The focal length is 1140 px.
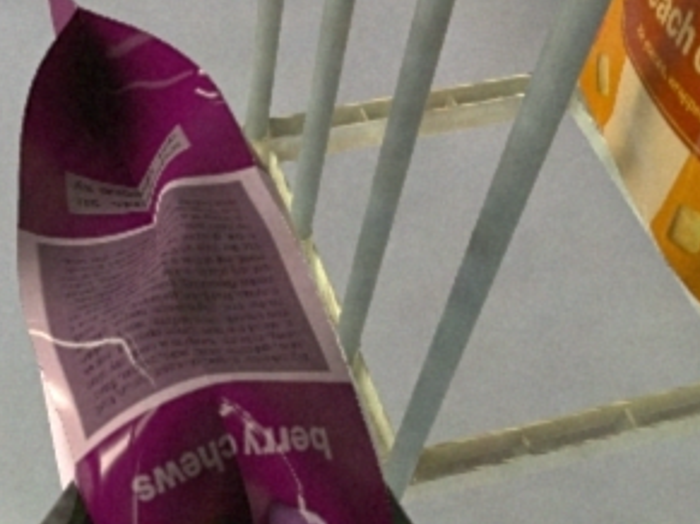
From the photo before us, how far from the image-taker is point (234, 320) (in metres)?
0.194

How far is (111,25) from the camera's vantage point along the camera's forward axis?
24.3 cm

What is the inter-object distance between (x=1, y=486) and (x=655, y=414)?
360 mm

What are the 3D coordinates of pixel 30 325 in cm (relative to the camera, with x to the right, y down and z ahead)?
(-5.6, 1.1, 19.5)

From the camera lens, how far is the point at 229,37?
848 millimetres

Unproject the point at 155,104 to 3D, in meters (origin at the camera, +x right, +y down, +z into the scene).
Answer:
(-0.042, -0.034, 0.244)

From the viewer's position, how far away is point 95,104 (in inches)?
10.16

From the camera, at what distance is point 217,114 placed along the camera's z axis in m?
0.229

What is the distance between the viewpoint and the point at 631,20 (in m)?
0.429

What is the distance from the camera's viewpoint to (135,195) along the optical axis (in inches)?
9.09

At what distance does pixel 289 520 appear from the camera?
0.582ft

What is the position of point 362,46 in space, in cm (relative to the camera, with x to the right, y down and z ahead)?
(0.7, -15.8, 86.3)

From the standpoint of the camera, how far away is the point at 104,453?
0.176 metres
